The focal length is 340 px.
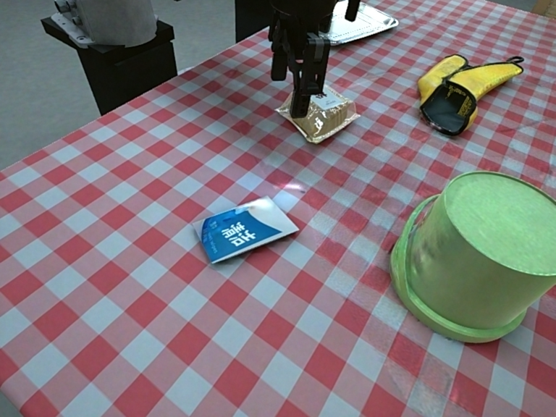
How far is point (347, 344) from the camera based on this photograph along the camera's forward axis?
347 mm

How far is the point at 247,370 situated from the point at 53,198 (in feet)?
1.072

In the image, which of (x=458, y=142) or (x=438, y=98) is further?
(x=438, y=98)

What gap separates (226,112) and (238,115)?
2.1cm

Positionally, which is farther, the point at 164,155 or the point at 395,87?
the point at 395,87

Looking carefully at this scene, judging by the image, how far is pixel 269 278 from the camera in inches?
15.29

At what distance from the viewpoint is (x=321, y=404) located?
31.0 cm

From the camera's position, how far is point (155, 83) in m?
0.751

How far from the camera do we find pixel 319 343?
0.345m

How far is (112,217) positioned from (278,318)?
0.240 m

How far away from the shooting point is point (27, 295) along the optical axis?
35.5 centimetres

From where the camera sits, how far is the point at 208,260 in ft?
1.304

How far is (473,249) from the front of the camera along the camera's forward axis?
0.290 meters

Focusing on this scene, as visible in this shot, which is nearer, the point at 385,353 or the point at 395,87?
the point at 385,353

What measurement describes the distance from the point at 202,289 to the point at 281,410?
0.468 feet

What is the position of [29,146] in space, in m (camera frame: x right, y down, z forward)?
(-1.103, -0.275, 1.523)

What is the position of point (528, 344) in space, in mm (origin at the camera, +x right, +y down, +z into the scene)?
(264, 143, 361)
